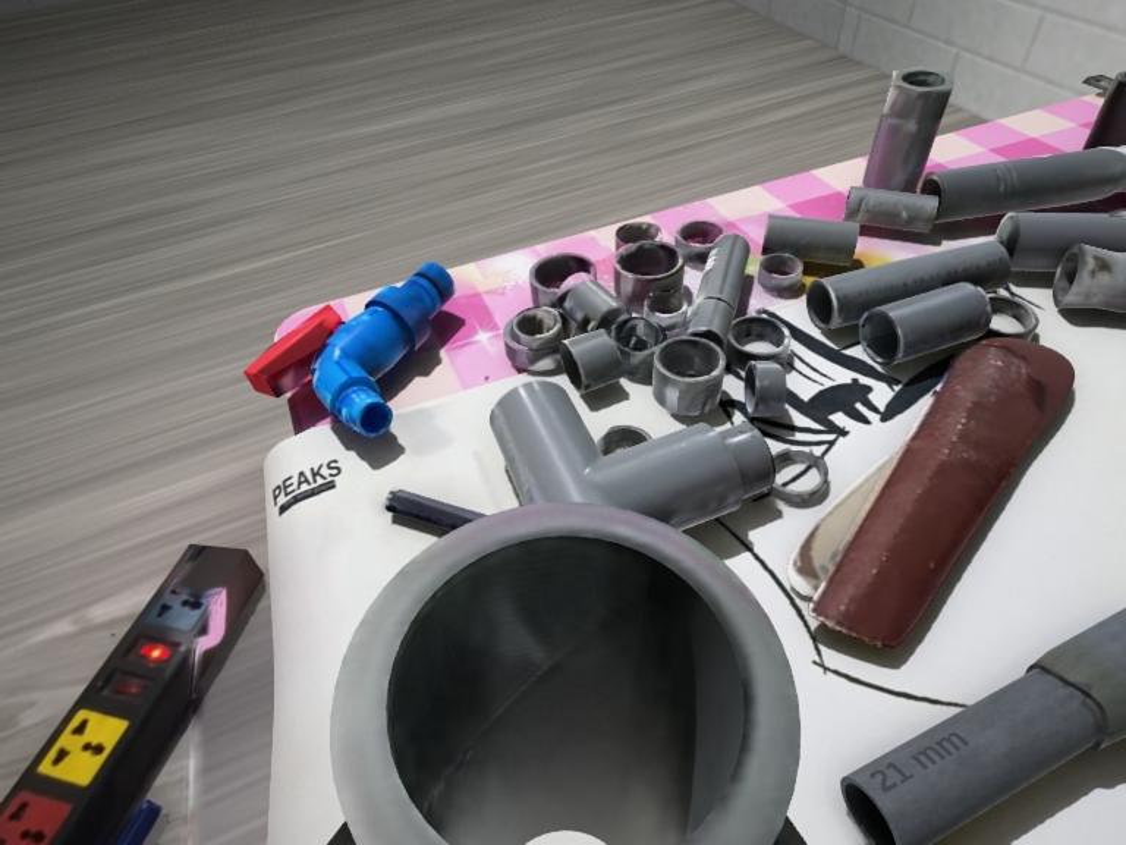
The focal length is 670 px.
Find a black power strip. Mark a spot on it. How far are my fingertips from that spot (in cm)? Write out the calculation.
Where the fingertips would meet: at (568, 773), depth ≈ 9.5 cm
Black power strip: at (185, 611), depth ≈ 51.9 cm
Forward = object depth - fingertip depth = 51.9 - 9.5 = 42.4 cm
Right of the fingertips ≈ -29.3 cm
Down from the fingertips ≈ 9.6 cm
Straight-line distance = sqrt(forward^2 + right^2 + down^2) = sqrt(42.4^2 + (-29.3)^2 + 9.6^2) = 52.4 cm
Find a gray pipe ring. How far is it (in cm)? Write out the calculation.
Pixel: (651, 302)
Opposite edges: (644, 311), (687, 311)
Span in pixels = 687 - 644 = 43 px
True span ≈ 2.1 cm
Depth = focal length * true span / span in pixels = 670 * 2.1 / 43 = 32.7 cm
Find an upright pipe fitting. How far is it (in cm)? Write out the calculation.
Pixel: (906, 137)
Opposite edges: (878, 120), (935, 138)
Span in pixels = sqrt((935 - 878)^2 + (138 - 120)^2) = 60 px
True span ≈ 3.2 cm
Depth = focal length * true span / span in pixels = 670 * 3.2 / 60 = 35.7 cm
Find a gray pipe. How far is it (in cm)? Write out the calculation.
Pixel: (988, 187)
Opposite edges: (1019, 158), (1026, 209)
Span in pixels = sqrt((1026 - 1019)^2 + (209 - 158)^2) = 51 px
True span ≈ 2.7 cm
Depth = focal length * true span / span in pixels = 670 * 2.7 / 51 = 35.5 cm
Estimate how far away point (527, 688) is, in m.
0.081
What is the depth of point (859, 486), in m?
0.250
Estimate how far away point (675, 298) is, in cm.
33.2
